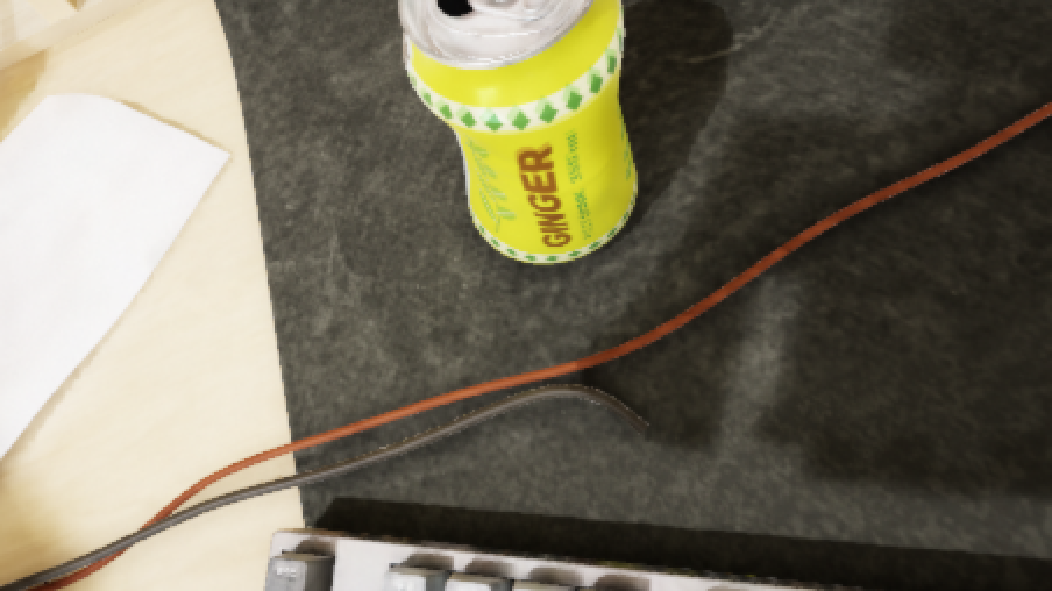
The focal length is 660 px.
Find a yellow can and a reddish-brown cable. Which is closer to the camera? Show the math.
Yellow can: pixel (536, 61), depth ~ 16.1 cm
Reddish-brown cable: pixel (734, 285), depth ~ 23.3 cm
Comparison: 16.1 < 23.3
Answer: yellow can
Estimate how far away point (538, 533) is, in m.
0.220
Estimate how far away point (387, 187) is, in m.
0.297
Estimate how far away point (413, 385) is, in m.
0.254
